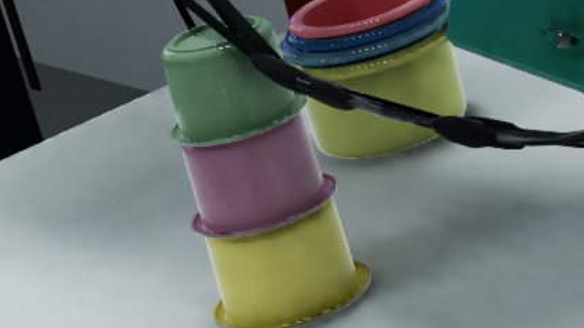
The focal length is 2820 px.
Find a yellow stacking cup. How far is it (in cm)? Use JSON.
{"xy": [311, 254], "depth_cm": 109.6}
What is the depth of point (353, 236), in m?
1.18
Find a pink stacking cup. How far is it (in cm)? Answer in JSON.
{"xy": [244, 205], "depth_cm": 108.9}
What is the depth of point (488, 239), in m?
1.13
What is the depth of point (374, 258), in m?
1.14
